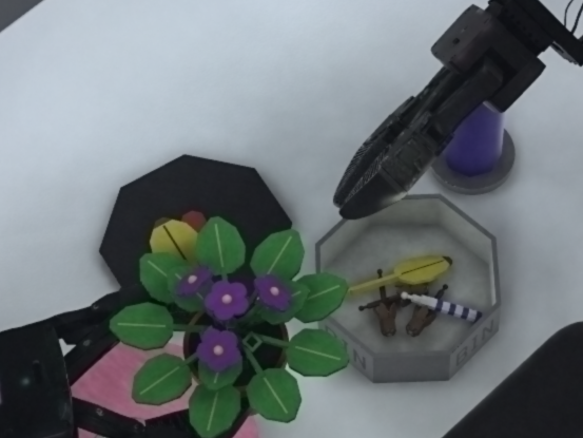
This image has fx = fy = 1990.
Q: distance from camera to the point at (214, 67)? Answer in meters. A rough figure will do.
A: ~1.8 m
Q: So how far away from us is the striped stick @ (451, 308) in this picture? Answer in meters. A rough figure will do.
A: ~1.6 m
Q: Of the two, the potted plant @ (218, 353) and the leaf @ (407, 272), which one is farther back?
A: The leaf
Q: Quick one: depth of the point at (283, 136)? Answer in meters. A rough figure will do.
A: ~1.7 m
